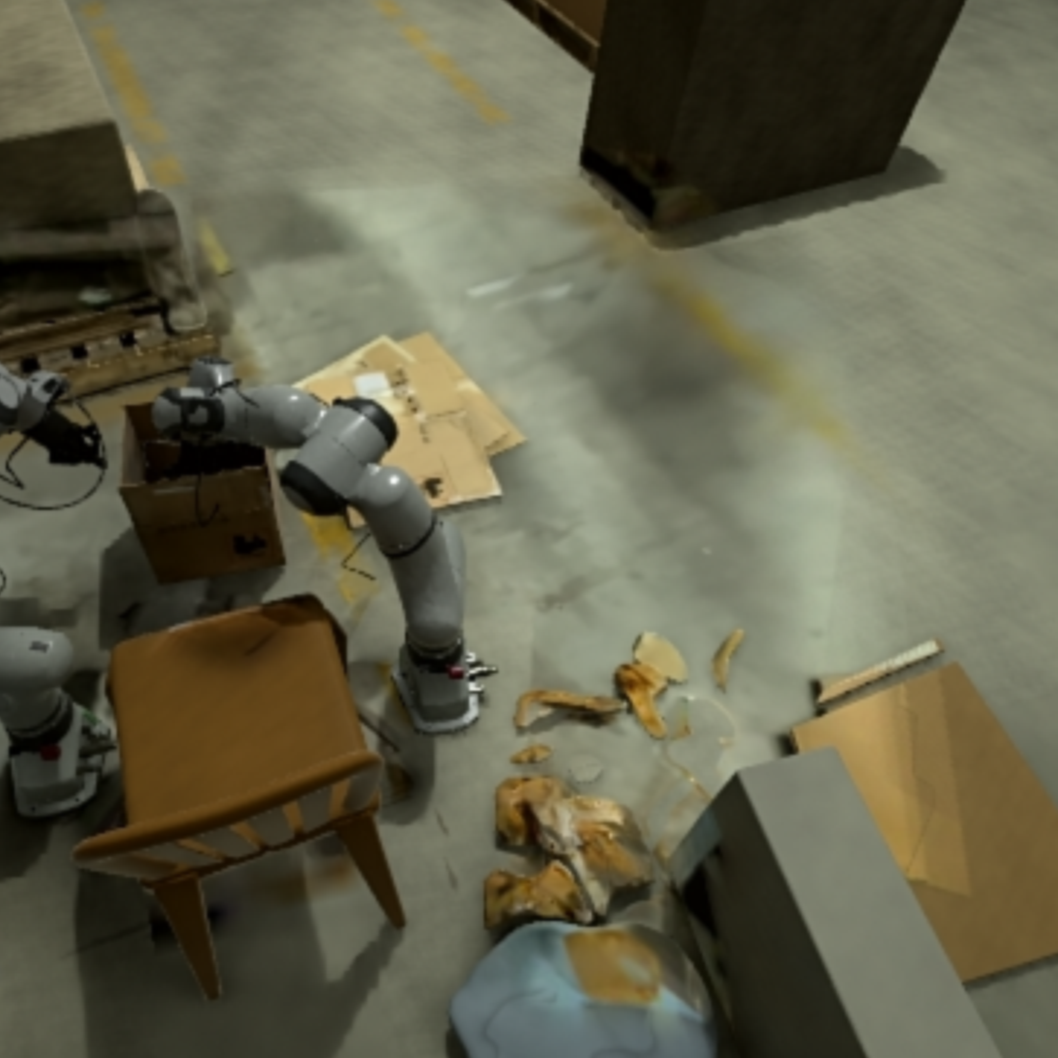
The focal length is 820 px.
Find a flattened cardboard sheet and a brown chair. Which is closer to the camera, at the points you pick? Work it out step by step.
Flattened cardboard sheet: at (394, 357), depth ≈ 240.8 cm
Brown chair: at (287, 770), depth ≈ 121.5 cm
Compare the depths: 121.5 < 240.8
Closer: brown chair
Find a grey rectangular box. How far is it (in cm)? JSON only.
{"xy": [785, 928], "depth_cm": 114.6}
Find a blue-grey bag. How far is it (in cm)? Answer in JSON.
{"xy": [552, 1036], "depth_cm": 129.6}
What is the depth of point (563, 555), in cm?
200.4
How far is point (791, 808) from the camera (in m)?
1.18
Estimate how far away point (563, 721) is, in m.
1.74
